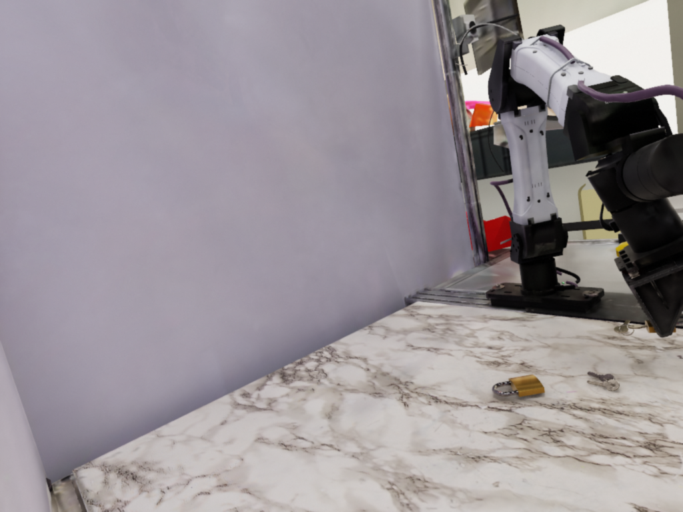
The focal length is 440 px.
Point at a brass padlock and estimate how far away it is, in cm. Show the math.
Location: (525, 384)
Opposite edges: (492, 391), (540, 383)
Span in the image = √((540 − 492)² + (391 − 383)²) = 49 px
True span ≈ 5.9 cm
Depth = focal length × true span / span in the image = 440 × 5.9 / 49 = 53.0 cm
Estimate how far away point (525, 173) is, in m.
0.741
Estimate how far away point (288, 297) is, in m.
0.852
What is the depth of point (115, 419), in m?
0.660
